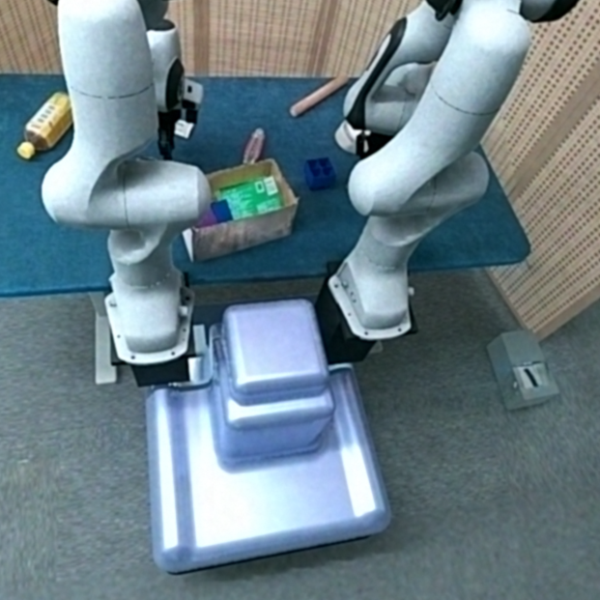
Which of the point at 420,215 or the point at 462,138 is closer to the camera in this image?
the point at 462,138

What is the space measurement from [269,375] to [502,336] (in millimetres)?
1266

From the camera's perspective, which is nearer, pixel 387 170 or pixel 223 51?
pixel 387 170

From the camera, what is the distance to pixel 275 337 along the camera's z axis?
1.042 meters

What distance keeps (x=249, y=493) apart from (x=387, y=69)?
101.4cm

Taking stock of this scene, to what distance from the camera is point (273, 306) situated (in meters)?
1.080

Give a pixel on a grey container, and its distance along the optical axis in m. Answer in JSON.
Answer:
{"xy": [523, 381], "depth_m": 1.856}

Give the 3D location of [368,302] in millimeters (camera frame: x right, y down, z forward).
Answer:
(144, 7, 1060)

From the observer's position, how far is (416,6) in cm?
179.6

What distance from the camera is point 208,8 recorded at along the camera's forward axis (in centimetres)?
187.6

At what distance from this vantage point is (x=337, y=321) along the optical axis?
1193 millimetres

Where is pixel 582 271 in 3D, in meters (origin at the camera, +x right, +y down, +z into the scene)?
(0.966, -0.095, 1.741)

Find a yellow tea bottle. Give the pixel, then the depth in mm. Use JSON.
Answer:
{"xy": [57, 108], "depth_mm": 1225}

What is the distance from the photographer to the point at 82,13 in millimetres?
532

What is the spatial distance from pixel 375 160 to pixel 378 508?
877 millimetres

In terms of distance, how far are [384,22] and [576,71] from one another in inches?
28.33

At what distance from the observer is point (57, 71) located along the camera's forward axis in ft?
6.390

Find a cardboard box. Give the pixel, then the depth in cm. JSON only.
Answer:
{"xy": [217, 241], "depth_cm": 110.5}

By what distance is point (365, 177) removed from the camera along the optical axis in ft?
2.715

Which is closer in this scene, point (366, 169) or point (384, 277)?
point (366, 169)
